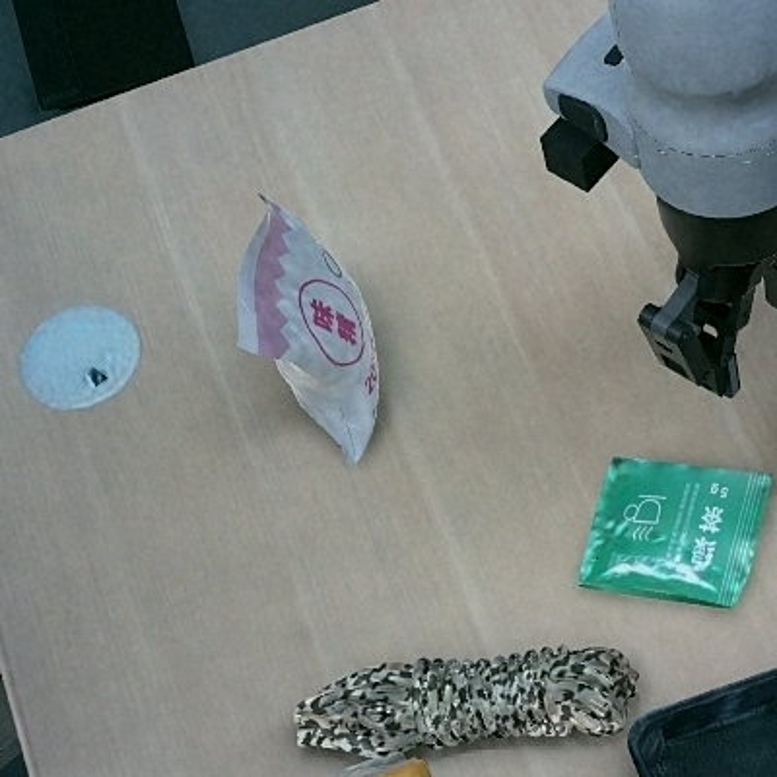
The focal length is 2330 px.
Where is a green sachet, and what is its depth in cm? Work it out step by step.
Pixel: (634, 535)
Edge pixels: (592, 518), (757, 543)
Size in pixels = sqrt((757 - 592)^2 + (543 - 518)^2) = 167 px
Physical size ≈ 9.8 cm
Depth = focal length * physical size / size in pixels = 2330 * 9.8 / 167 = 136.7 cm
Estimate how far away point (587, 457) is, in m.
1.386
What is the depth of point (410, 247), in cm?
148.2
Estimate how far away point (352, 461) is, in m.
1.396
